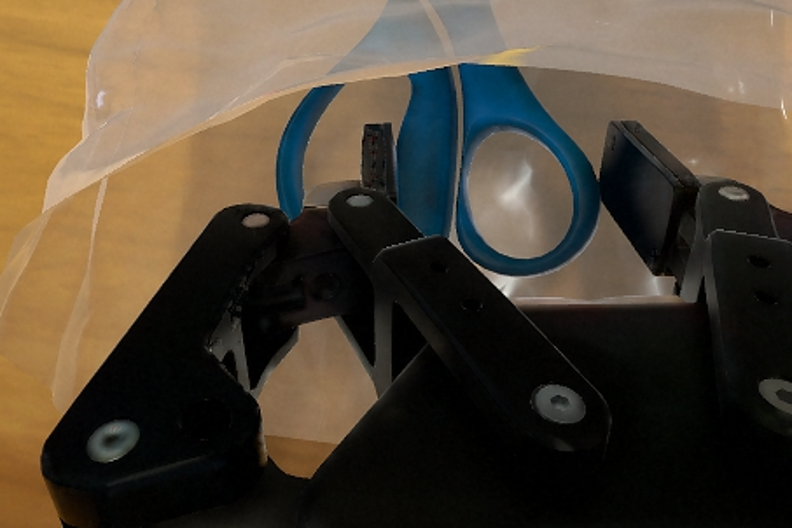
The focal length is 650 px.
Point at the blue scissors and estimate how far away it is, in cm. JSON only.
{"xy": [509, 107], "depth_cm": 16.6}
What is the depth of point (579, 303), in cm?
9.8
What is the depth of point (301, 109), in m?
0.164
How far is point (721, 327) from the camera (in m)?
0.083
